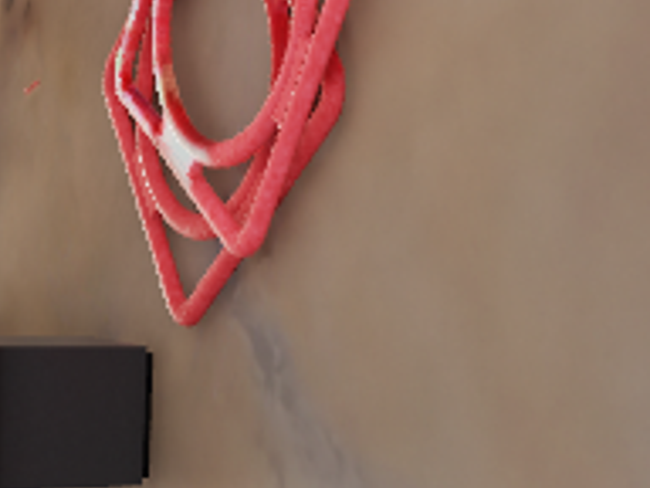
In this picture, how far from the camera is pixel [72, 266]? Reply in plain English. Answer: From where the picture was taken, pixel [72, 266] is about 5.0 ft away.
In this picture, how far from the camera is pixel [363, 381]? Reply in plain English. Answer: From where the picture was taken, pixel [363, 381] is about 3.5 ft away.
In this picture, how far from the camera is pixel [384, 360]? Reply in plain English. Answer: From where the picture was taken, pixel [384, 360] is about 3.5 ft away.
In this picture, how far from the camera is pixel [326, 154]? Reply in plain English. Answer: From where the picture was taken, pixel [326, 154] is about 3.7 ft away.
